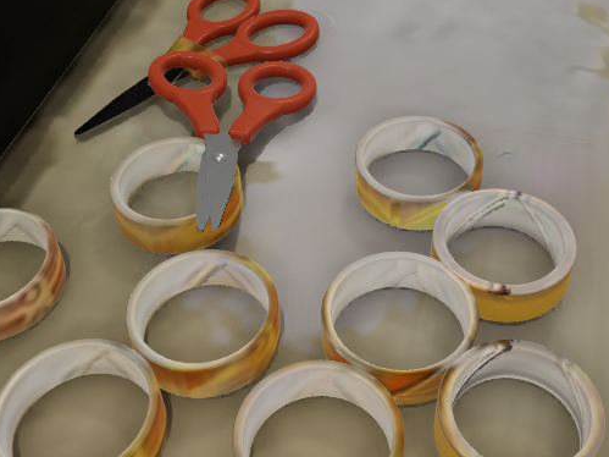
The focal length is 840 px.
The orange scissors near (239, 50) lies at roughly 28.4 cm from the camera.
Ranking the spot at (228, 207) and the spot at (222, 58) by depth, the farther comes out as the spot at (222, 58).
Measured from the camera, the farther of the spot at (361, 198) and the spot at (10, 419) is the spot at (361, 198).
